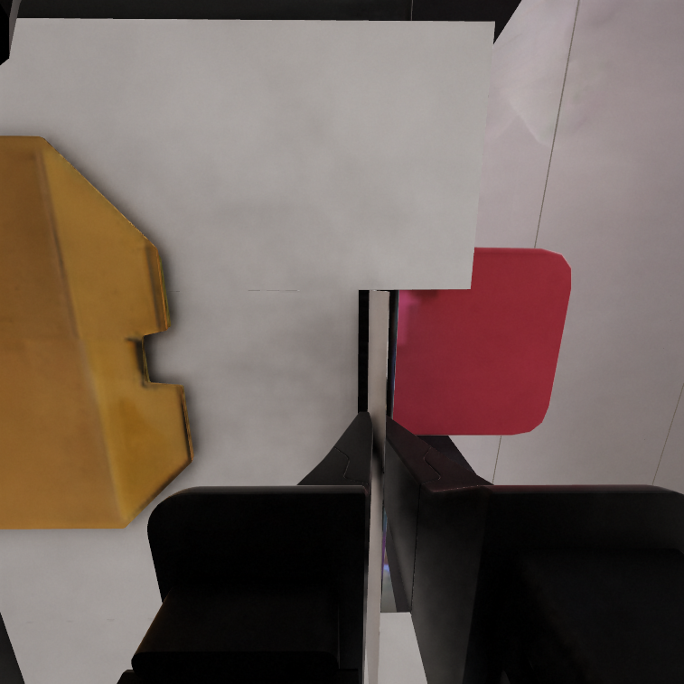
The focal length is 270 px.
Question: What is the distance between the camera and pixel x=127, y=101?
Answer: About 10.1 cm

Question: what depth is pixel x=288, y=56 at
Answer: About 9.9 cm

Question: Estimate how far from the lens pixel x=121, y=522 is.
Answer: About 13.3 cm

Question: For my depth test, please say which of pixel x=248, y=301 and pixel x=581, y=167 is the farther object.
Answer: Pixel x=581, y=167

